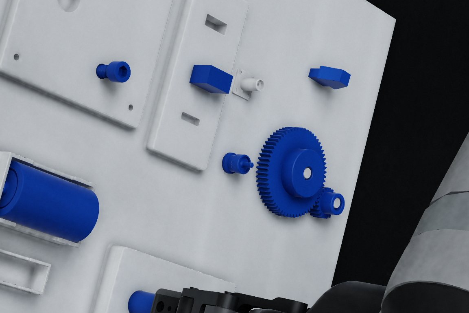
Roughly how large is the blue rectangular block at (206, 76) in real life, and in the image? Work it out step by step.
True span ≈ 2.7 cm
Opposite edges: (192, 70), (230, 88)
Span in pixels = √((230 - 192)² + (88 - 70)²) = 42 px
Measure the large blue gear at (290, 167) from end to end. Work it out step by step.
True span ≈ 6.2 cm
Opposite edges: (288, 217), (293, 127)
Span in pixels = √((293 - 288)² + (217 - 127)²) = 90 px
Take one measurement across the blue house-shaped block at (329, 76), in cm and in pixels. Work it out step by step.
True span ≈ 2.9 cm
Opposite edges: (309, 71), (348, 82)
Span in pixels = √((348 - 309)² + (82 - 71)²) = 41 px
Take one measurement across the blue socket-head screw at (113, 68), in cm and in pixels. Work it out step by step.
True span ≈ 1.2 cm
Opposite edges: (113, 61), (113, 82)
Span in pixels = 82 - 61 = 21 px
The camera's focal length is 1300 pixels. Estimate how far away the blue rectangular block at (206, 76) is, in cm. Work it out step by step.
Depth = focal length × true span / span in pixels = 1300 × 2.7 / 42 = 83.6 cm
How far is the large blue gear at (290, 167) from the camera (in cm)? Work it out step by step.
Depth = focal length × true span / span in pixels = 1300 × 6.2 / 90 = 89.6 cm
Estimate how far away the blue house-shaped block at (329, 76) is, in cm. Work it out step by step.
Depth = focal length × true span / span in pixels = 1300 × 2.9 / 41 = 92.0 cm
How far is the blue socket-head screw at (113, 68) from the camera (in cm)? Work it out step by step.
Depth = focal length × true span / span in pixels = 1300 × 1.2 / 21 = 74.3 cm
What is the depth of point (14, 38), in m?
0.732
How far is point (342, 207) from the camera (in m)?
0.926
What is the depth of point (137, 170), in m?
0.815
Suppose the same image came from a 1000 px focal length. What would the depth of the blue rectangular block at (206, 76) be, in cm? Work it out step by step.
Depth = focal length × true span / span in pixels = 1000 × 2.7 / 42 = 64.3 cm
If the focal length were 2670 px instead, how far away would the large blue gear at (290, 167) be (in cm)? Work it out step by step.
Depth = focal length × true span / span in pixels = 2670 × 6.2 / 90 = 183.9 cm
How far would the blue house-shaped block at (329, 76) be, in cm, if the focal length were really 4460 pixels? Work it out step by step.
Depth = focal length × true span / span in pixels = 4460 × 2.9 / 41 = 315.5 cm
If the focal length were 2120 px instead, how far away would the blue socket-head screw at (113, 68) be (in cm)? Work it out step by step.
Depth = focal length × true span / span in pixels = 2120 × 1.2 / 21 = 121.1 cm
